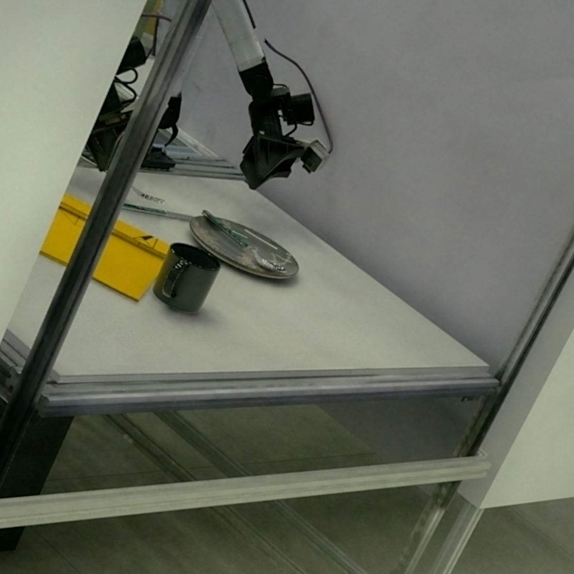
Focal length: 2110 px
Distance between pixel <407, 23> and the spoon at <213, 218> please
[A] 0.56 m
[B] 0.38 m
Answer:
A
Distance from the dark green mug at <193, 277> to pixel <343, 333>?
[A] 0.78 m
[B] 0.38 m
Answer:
B
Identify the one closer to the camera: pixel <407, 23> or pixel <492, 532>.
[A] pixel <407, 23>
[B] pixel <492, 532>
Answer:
A
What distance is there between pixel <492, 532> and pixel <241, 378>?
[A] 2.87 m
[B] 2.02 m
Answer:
B
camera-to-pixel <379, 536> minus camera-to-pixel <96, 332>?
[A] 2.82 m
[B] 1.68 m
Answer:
B
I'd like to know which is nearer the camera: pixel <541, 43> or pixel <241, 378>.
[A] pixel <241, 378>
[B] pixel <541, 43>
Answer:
A
